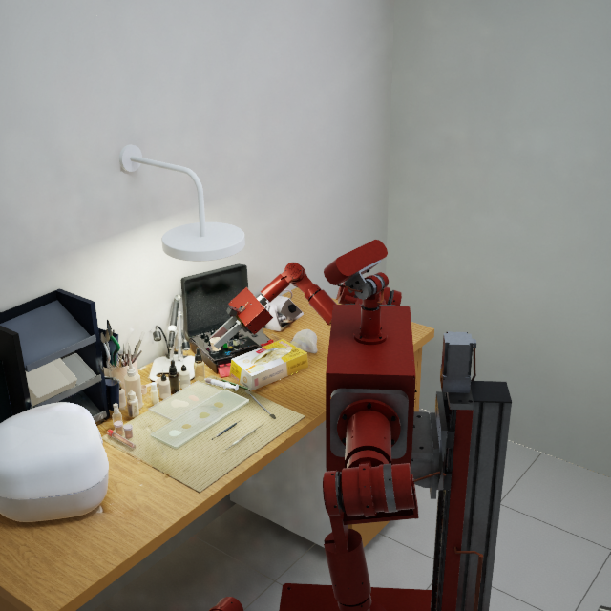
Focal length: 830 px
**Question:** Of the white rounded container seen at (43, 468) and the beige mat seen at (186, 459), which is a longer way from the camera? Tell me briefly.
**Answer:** Farther: the beige mat

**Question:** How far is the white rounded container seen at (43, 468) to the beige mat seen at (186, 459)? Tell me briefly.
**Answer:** Estimated: 1.3 ft.

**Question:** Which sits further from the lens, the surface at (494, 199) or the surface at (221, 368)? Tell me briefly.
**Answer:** Farther: the surface at (494, 199)

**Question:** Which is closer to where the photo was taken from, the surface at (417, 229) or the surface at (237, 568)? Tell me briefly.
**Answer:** Should be the surface at (237, 568).

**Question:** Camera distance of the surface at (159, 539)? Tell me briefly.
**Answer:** Roughly 6.0 ft.

